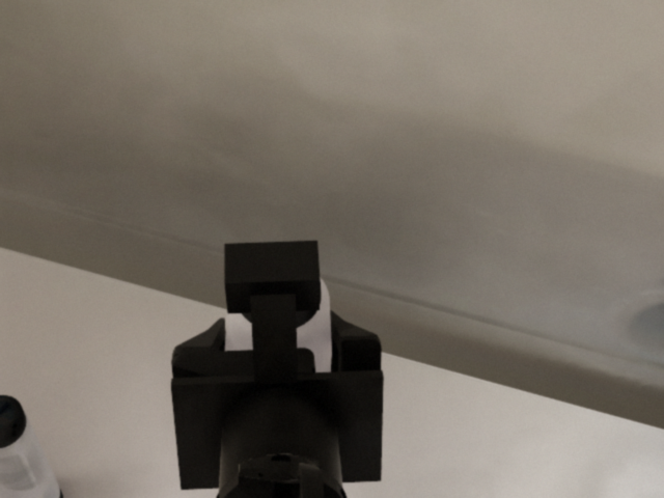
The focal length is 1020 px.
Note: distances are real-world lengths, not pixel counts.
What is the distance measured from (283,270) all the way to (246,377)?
69 millimetres

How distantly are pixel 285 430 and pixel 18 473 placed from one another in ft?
1.116

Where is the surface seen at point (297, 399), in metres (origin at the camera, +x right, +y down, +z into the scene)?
(-0.017, 0.072, 0.487)

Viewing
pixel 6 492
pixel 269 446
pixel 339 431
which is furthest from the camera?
pixel 6 492

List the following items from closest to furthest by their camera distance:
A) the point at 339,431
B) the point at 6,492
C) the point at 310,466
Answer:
the point at 310,466 → the point at 339,431 → the point at 6,492

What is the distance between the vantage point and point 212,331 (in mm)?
553

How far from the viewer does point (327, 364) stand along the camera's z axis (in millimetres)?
566

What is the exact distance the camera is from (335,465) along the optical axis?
0.467m

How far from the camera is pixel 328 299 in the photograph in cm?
53.6

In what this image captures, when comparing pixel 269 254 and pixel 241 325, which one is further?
pixel 241 325

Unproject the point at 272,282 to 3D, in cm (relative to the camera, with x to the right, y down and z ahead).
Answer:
(-2.6, 1.5, 45.1)

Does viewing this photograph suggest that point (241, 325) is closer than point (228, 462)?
No

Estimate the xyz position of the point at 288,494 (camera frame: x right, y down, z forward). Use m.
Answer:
(-0.019, 0.107, 0.445)

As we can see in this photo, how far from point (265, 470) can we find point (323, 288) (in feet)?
0.432

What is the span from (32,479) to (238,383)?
322 mm

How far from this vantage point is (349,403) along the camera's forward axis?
1.642 ft

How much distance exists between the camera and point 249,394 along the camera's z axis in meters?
0.494

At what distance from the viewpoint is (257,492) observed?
0.439 metres

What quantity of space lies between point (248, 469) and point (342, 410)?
8.3cm

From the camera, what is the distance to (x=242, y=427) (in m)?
0.476

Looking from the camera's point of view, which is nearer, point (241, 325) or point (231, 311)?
point (231, 311)

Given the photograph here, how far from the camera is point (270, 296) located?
0.452 meters
